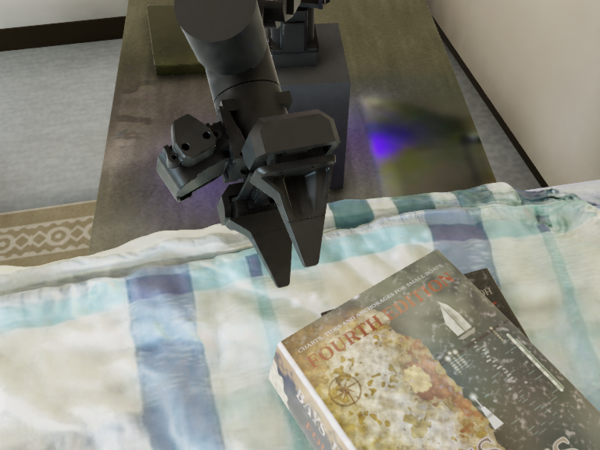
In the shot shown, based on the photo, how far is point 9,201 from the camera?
200.7 cm

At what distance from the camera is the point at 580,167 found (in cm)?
182.6

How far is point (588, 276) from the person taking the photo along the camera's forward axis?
1.971 ft

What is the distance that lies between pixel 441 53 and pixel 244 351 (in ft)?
2.736

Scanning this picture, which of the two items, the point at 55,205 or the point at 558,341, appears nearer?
the point at 558,341

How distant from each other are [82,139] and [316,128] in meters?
1.936

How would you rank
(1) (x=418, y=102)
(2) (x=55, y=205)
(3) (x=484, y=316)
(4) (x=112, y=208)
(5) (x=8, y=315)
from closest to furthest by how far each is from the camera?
(3) (x=484, y=316) < (5) (x=8, y=315) < (4) (x=112, y=208) < (1) (x=418, y=102) < (2) (x=55, y=205)

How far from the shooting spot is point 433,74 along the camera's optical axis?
45.46 inches

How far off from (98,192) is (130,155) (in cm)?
8.8

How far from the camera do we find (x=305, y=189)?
1.506 ft

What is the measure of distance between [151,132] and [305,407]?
27.87 inches

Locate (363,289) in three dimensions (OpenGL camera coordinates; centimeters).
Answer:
(6.0, -6.0, -59.5)

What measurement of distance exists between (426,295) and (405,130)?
1.986 feet

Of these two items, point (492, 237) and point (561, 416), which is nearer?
point (561, 416)

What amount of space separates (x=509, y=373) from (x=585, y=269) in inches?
8.06

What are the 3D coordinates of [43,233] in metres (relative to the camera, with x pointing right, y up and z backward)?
(-0.771, -0.027, -1.911)

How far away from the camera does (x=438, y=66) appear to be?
1.169 m

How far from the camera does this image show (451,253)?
621 mm

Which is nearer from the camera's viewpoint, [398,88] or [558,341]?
[558,341]

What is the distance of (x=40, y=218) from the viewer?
1.952 meters

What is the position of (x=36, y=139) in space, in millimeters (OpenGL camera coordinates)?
(-911, 296, -2197)

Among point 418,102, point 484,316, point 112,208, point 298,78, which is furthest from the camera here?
point 418,102

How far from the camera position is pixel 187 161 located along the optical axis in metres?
0.465
